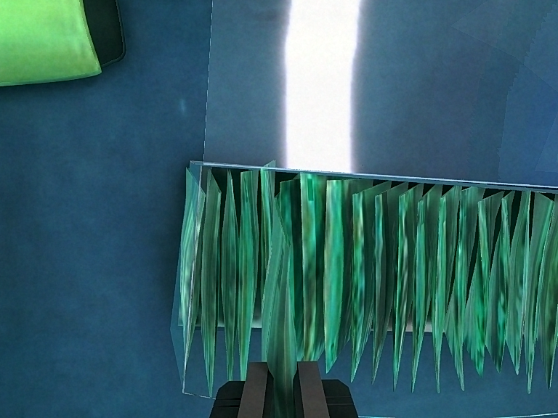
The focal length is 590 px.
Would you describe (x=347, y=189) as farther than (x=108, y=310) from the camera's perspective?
No

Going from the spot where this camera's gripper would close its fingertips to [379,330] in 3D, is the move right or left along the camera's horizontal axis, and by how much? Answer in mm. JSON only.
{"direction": "right", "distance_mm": 46}

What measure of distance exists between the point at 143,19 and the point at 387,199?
6.16 inches

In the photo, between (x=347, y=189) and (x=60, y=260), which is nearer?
(x=347, y=189)

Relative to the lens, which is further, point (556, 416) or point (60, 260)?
point (556, 416)

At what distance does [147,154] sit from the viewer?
31.4cm

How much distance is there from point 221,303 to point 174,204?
61mm

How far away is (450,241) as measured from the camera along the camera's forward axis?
29.0 centimetres

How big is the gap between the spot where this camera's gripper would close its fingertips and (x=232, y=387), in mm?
15

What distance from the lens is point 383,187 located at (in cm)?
31.7

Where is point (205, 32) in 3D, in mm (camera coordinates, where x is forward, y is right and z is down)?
(313, -39, -94)

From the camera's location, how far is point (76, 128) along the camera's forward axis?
30.5 cm

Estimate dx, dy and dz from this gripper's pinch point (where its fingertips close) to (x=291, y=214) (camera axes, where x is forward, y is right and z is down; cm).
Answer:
(11.8, 0.4, -4.8)

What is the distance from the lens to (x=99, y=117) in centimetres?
30.7

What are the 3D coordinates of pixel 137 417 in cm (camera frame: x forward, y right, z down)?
(32.9, -7.9, 11.7)

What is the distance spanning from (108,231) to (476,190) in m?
0.197

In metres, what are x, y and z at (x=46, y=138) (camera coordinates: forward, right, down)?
(0.303, -0.120, -0.037)

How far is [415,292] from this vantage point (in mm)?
271

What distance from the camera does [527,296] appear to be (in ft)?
1.031

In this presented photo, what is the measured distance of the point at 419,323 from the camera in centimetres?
27.4

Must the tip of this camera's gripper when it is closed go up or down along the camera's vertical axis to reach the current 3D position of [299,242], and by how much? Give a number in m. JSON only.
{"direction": "up", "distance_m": 0.034}

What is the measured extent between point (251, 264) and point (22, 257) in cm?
13.4

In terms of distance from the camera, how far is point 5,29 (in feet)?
0.908

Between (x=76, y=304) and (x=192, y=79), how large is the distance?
136 mm

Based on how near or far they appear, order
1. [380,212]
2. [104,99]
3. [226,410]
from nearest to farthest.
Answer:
[226,410], [380,212], [104,99]

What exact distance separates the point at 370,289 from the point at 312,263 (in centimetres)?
4.5

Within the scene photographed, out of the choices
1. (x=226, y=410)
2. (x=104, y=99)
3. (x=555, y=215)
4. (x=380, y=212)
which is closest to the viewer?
(x=226, y=410)
